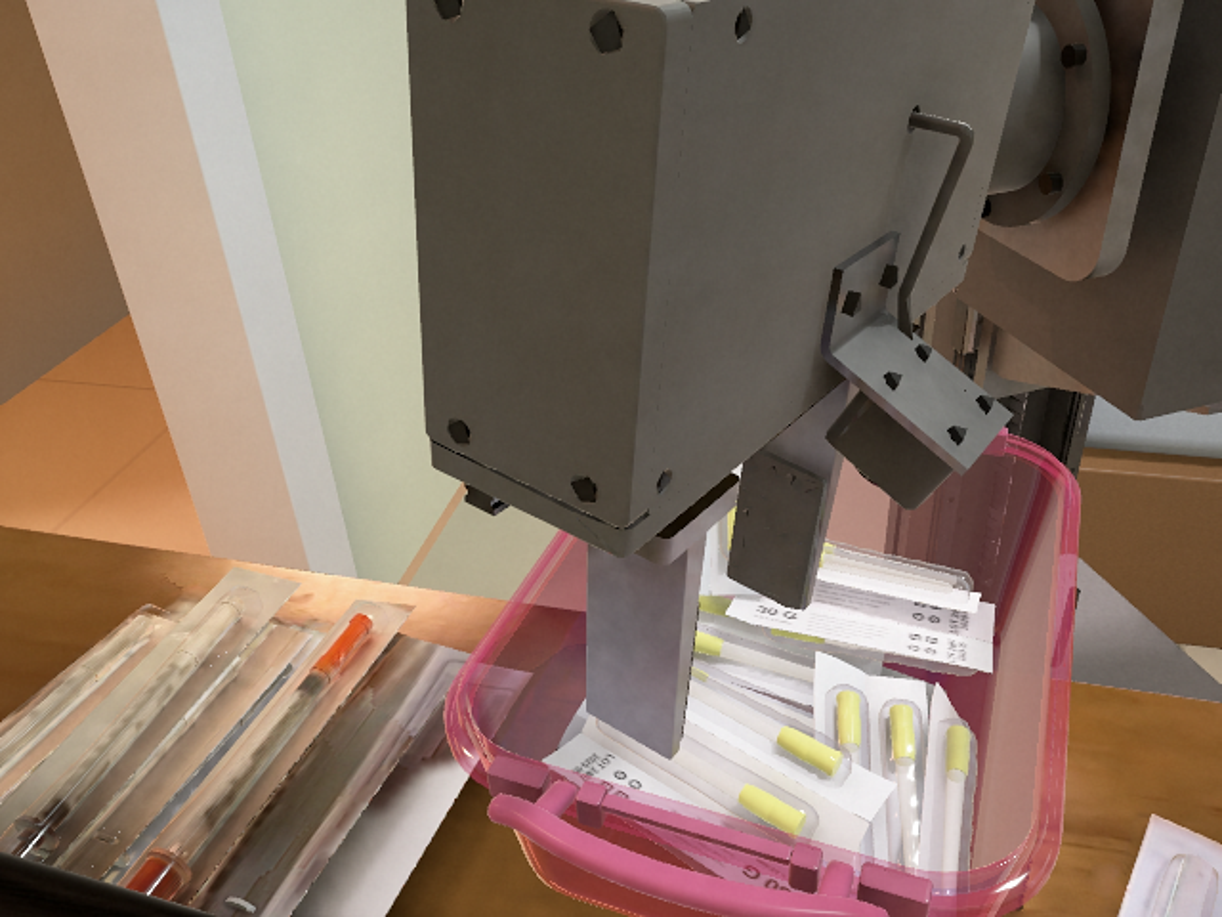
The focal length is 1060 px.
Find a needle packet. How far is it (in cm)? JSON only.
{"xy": [946, 728], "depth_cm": 30.7}
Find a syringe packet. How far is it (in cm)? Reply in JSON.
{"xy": [210, 625], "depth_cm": 33.9}
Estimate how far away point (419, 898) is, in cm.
29.2
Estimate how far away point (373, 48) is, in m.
1.556
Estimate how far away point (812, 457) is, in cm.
27.5
